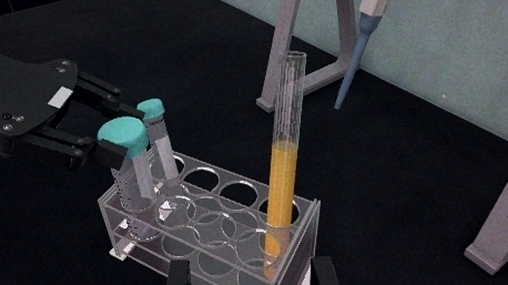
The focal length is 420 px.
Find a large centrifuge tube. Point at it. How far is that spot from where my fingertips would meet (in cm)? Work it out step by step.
Where the fingertips would meet: at (249, 262), depth: about 17.3 cm
Large centrifuge tube: at (134, 175), depth: about 30.0 cm
Ahead = object depth - fingertip depth = 30.0 - 17.3 = 12.7 cm
Right of the fingertips: about -7.5 cm
Down from the fingertips: about -1.3 cm
Distance = sqrt(ahead^2 + right^2 + down^2) = sqrt(12.7^2 + (-7.5)^2 + (-1.3)^2) = 14.8 cm
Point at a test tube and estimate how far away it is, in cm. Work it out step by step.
Position in the image: (287, 118)
Edge pixels: (272, 138), (298, 139)
Size in the image = sqrt((298 - 272)^2 + (139 - 138)^2) = 26 px
Physical size: about 1.7 cm
Depth = focal length * physical size / size in the image = 420 * 1.7 / 26 = 27.5 cm
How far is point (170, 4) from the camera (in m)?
0.84
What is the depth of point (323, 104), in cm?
53.5
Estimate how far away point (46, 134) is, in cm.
26.1
